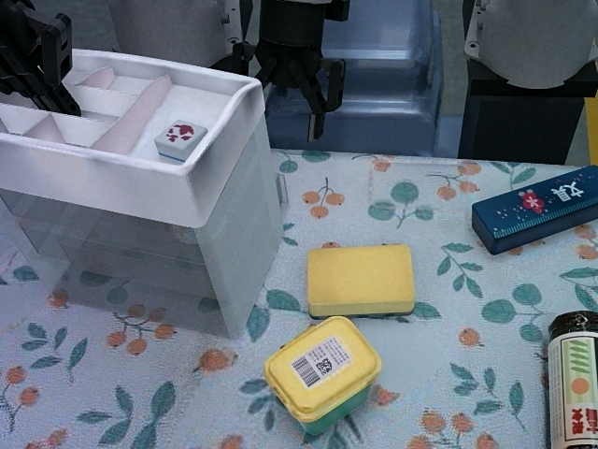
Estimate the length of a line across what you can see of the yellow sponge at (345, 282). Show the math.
True span ~ 11.0 cm
Edges: (307, 284), (413, 279)
Span in the image = sqrt((413 - 307)**2 + (284 - 279)**2) = 106 px
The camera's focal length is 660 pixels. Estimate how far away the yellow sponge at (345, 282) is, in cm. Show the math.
Distance = focal length * true span / span in the image = 660 * 11.0 / 106 = 68.5 cm
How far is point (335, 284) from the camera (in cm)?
68.4
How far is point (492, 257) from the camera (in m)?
0.74
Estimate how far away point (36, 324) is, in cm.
69.7
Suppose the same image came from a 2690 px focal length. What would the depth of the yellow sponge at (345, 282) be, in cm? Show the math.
Distance = focal length * true span / span in the image = 2690 * 11.0 / 106 = 279.2 cm
